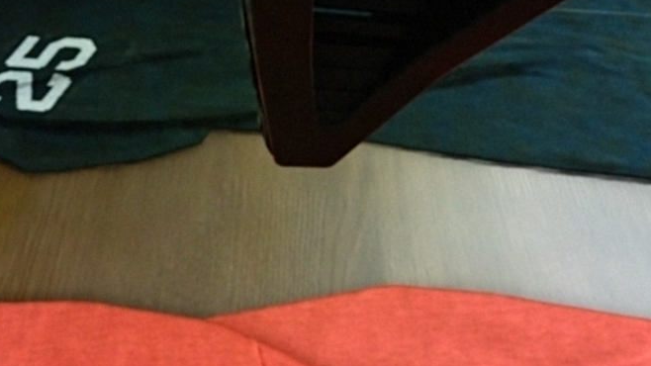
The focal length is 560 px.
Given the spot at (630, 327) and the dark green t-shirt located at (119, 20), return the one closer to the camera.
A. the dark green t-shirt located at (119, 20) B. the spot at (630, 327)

B. the spot at (630, 327)

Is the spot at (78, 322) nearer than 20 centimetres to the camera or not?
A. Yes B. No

B. No

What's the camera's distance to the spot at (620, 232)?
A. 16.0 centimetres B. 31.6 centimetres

B. 31.6 centimetres

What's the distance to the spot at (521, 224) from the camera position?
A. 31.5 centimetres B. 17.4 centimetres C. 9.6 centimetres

A. 31.5 centimetres

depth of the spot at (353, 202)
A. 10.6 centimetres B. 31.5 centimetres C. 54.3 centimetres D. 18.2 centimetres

B. 31.5 centimetres

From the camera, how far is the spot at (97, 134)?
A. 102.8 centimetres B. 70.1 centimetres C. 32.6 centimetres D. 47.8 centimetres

C. 32.6 centimetres

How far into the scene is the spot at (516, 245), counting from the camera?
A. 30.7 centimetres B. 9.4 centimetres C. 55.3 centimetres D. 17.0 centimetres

A. 30.7 centimetres

